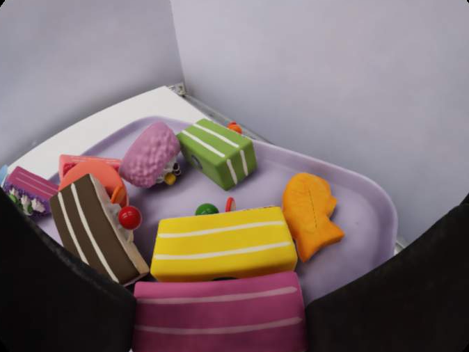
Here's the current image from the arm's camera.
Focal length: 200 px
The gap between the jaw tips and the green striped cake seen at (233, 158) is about 9.3 cm.
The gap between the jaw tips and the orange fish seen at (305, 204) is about 7.6 cm.
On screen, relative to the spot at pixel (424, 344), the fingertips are higher.
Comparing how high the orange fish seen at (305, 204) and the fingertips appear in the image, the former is higher.
